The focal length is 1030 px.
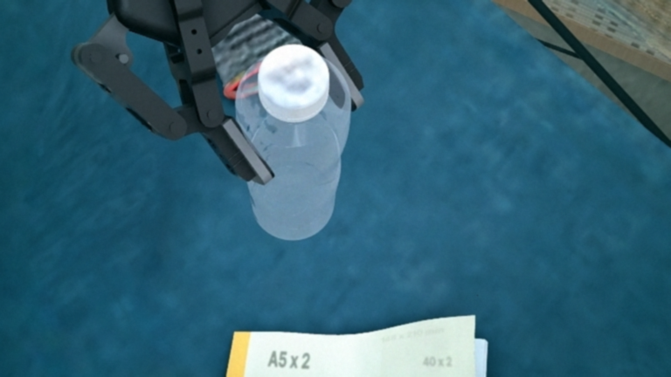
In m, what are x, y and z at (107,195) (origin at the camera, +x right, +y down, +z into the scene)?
(-0.144, 0.005, 0.649)

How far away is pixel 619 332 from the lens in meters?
0.612

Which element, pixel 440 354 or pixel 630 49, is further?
pixel 630 49

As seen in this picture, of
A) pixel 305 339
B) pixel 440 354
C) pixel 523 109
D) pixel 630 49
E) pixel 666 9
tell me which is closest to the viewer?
pixel 440 354

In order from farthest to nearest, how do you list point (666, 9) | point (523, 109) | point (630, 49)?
point (630, 49), point (666, 9), point (523, 109)

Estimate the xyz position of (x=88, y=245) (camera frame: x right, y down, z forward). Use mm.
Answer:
(-153, 35, 635)

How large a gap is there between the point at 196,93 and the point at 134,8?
47 millimetres

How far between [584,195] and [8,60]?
0.389 metres

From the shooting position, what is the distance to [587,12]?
56.90 inches

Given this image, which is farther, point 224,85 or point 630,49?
point 630,49

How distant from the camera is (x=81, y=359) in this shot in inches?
23.88

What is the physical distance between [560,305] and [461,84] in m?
0.161

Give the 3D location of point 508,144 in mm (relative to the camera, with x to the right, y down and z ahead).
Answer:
(112, -28, 662)

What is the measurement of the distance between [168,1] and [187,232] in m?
0.210

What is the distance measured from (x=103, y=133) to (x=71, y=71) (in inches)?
2.08

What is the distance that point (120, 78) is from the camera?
456mm

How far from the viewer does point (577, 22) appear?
4.839 feet

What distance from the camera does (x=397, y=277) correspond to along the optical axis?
0.627m

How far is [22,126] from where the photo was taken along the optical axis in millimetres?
669

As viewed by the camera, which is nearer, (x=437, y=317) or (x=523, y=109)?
(x=437, y=317)

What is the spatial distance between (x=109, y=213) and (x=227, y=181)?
76 millimetres

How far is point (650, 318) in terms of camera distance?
616mm

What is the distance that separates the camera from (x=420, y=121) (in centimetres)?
66.9
